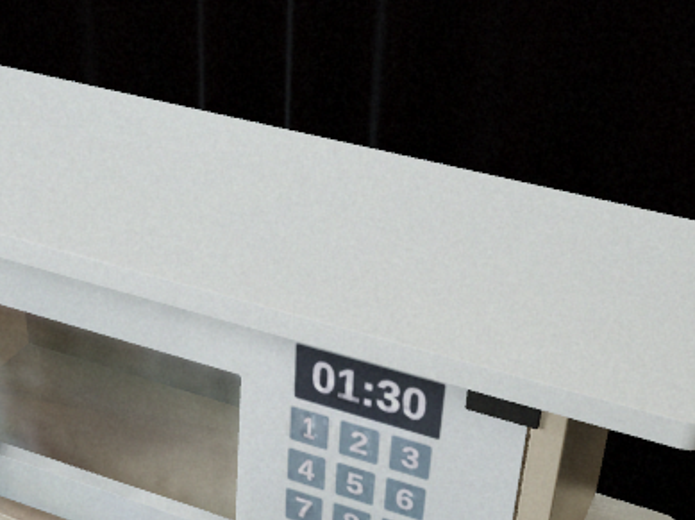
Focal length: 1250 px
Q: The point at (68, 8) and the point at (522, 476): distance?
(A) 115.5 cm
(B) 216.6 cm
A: (A)
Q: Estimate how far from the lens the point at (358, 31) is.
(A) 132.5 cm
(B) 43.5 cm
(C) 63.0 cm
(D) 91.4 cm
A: (A)
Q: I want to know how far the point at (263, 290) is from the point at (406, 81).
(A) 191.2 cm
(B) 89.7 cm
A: (B)
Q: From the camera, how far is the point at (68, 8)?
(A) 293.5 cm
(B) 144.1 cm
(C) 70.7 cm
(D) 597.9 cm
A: (B)
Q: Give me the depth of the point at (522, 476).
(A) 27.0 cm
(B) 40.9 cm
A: (B)
